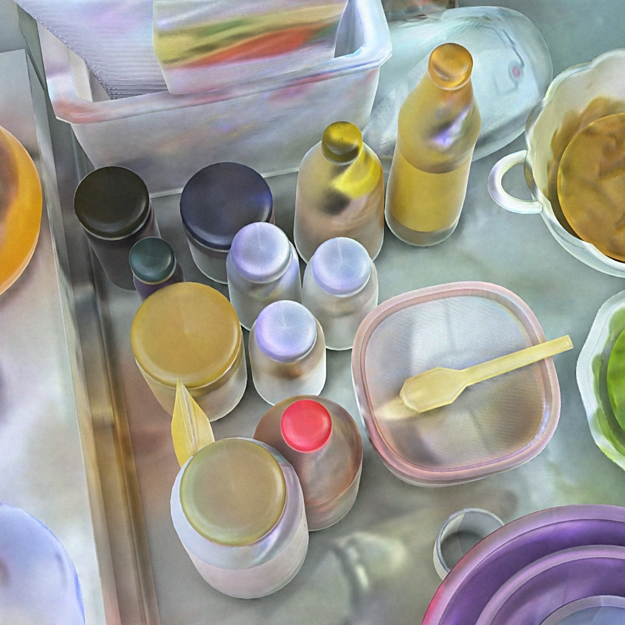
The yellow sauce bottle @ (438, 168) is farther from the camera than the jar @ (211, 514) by 12.6 cm.
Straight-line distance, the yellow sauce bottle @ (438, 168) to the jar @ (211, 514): 29.7 cm.
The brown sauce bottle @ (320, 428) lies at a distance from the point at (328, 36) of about 27.0 cm.
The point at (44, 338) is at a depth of 85.9 cm.
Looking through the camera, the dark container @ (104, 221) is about 86.7 cm away.
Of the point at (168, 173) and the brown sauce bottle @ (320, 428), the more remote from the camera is the point at (168, 173).
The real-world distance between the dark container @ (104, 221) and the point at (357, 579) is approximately 32.2 cm.
